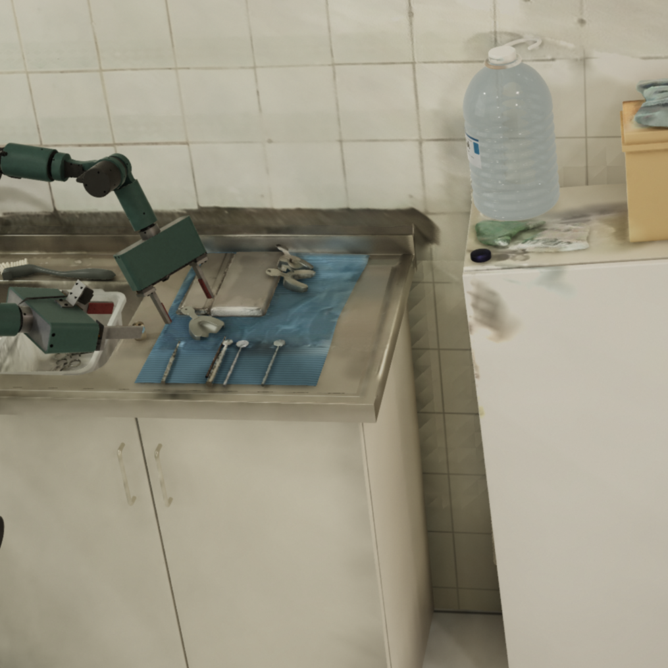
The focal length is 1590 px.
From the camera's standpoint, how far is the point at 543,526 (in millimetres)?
3008

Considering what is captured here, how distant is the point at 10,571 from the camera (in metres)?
3.076

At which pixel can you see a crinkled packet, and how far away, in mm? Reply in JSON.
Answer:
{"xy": [570, 232], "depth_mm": 2807}

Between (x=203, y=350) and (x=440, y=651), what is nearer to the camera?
(x=203, y=350)

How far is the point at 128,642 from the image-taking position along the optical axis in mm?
3119

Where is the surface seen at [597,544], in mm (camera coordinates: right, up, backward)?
(499, -399, -3013)

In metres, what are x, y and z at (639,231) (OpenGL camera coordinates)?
(0.526, 0.176, -2.738)

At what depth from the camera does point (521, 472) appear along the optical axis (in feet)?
9.675

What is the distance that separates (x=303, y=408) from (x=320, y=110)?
62.6 centimetres

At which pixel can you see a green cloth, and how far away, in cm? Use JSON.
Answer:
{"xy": [486, 232], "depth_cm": 285.0}

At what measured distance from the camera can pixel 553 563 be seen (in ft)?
10.009

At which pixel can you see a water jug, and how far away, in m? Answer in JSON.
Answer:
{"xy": [519, 142], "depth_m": 2.791}

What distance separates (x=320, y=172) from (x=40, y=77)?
0.575 meters

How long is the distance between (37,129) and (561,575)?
4.411 feet

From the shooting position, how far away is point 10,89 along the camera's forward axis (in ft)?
10.208

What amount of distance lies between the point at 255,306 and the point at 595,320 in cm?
63.7

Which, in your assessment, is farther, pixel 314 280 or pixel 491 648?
pixel 491 648

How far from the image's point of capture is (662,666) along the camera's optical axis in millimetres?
3149

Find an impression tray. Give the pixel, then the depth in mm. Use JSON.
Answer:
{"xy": [203, 324], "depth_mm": 2946}

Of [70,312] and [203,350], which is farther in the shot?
[203,350]

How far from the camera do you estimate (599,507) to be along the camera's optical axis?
2.968 meters
